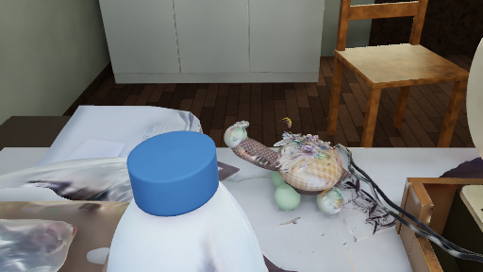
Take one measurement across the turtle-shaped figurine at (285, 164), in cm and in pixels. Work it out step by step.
True size ~ 9.1 cm
Opposite edges: (278, 205), (292, 133)
Size in pixels = sqrt((292 - 278)**2 + (205 - 133)**2) = 73 px
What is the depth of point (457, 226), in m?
0.407
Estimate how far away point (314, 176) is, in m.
0.443
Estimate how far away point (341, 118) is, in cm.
219.8
